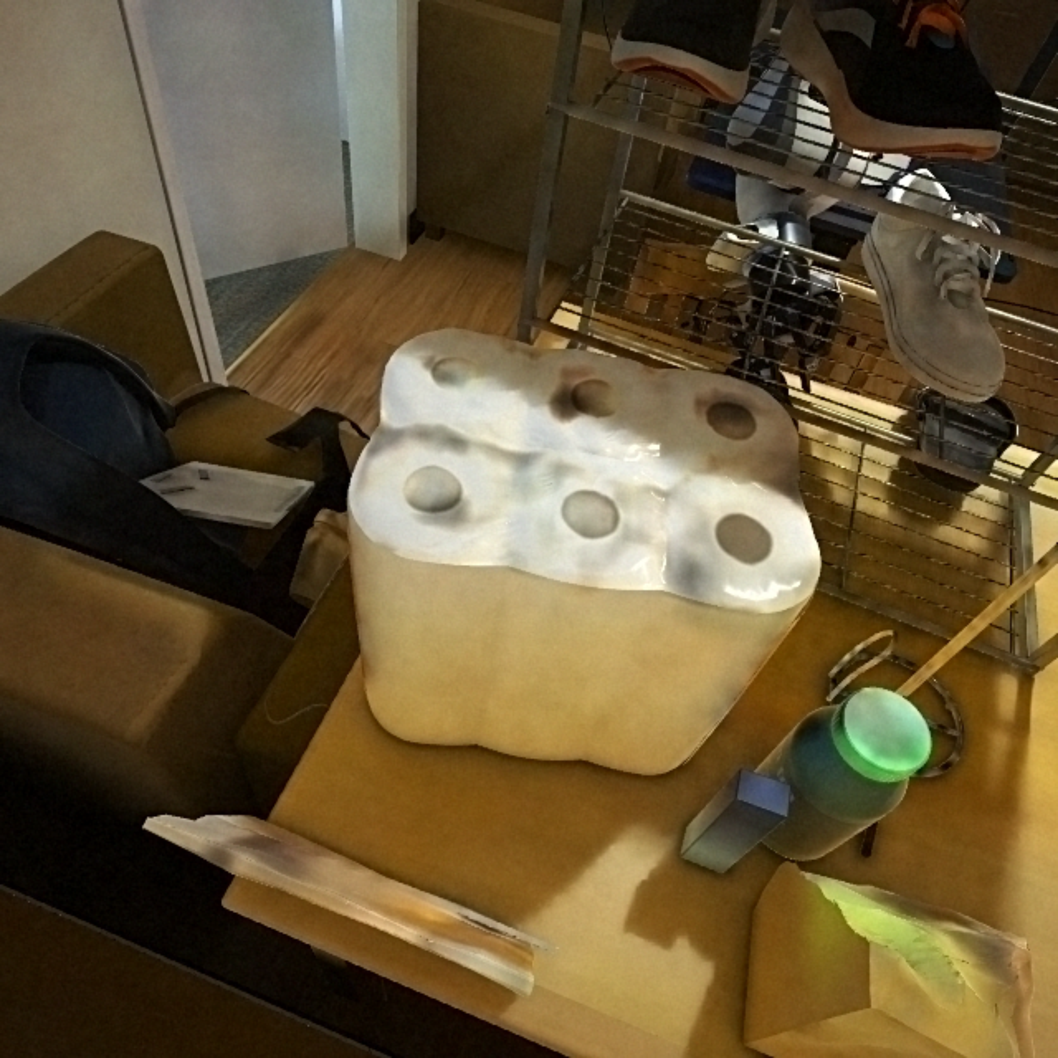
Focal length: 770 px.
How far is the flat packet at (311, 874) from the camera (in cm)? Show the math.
Real size ≈ 24.7 cm
Opposite edges: (171, 815), (533, 967)
Size in pixels = √((533 - 171)² + (967 - 815)²) = 393 px
Distance from the camera = focal length · real size / size in pixels = 770 · 24.7 / 393 = 48.4 cm
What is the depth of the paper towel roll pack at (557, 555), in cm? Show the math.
Real size ≈ 29.4 cm
Opposite edges: (347, 519), (811, 600)
Size in pixels = √((811 - 347)² + (600 - 519)²) = 471 px
Distance from the camera = focal length · real size / size in pixels = 770 · 29.4 / 471 = 48.1 cm
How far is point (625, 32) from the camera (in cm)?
58.0
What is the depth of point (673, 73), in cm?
54.7
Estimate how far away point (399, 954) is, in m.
0.59
